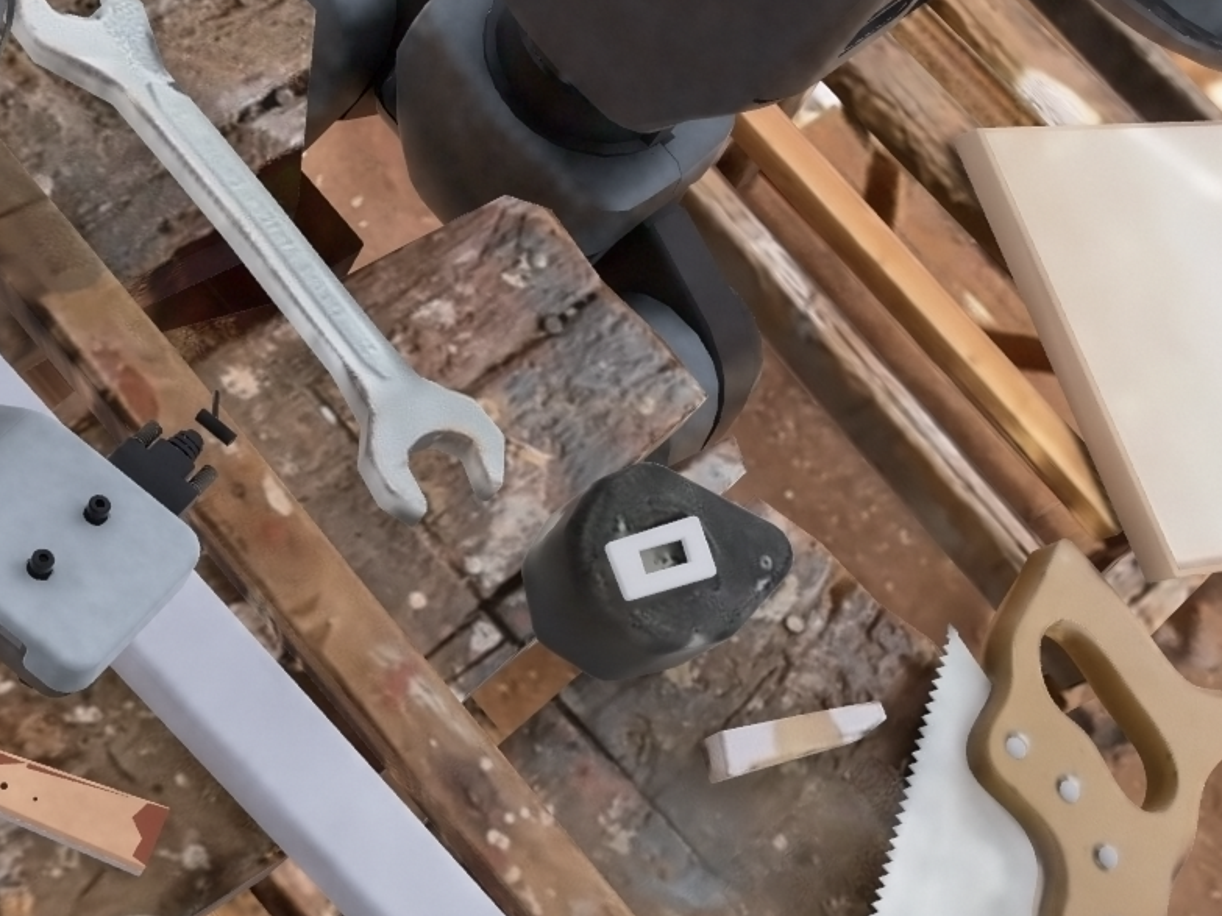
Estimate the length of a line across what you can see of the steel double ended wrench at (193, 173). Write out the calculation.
Physical size ≈ 20.9 cm
Endpoints: (58, 11), (424, 449)
Apparent size = √((424 − 58)² + (449 − 11)²) = 571 px
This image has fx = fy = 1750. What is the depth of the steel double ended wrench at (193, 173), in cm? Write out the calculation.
Depth = focal length × physical size / apparent size = 1750 × 20.9 / 571 = 64.1 cm
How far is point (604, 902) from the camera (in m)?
0.57
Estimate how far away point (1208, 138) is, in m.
1.33
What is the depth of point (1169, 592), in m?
1.16
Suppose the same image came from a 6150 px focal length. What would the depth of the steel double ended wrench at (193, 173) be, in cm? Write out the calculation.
Depth = focal length × physical size / apparent size = 6150 × 20.9 / 571 = 225.1 cm
